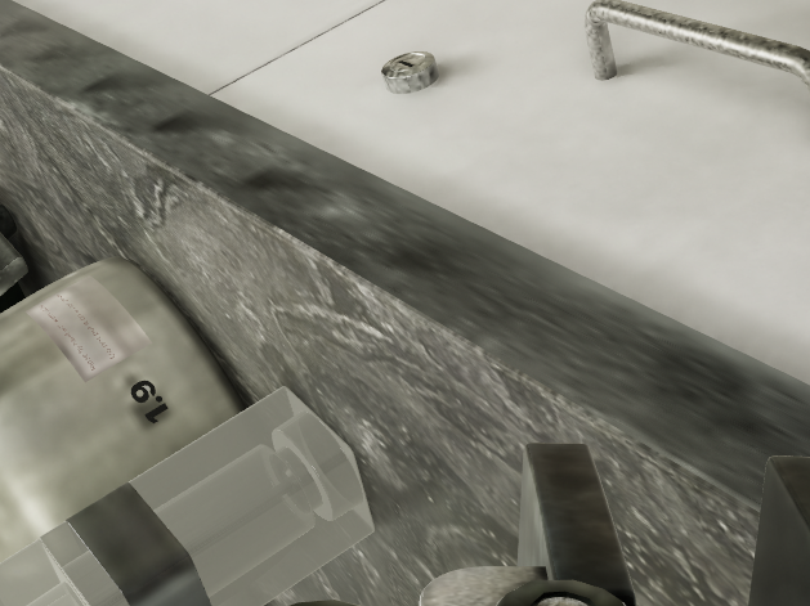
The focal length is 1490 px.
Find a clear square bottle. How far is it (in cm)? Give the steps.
Location: (182, 525)
Opposite edges: (171, 455), (263, 604)
Span in the image = sqrt((263 - 171)^2 + (604 - 455)^2) = 175 px
Real span ≈ 6.3 cm
Depth = focal length * real span / span in the image = 1490 * 6.3 / 175 = 53.6 cm
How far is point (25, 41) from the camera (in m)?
0.69
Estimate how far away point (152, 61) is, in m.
0.65
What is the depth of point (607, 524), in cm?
14.7
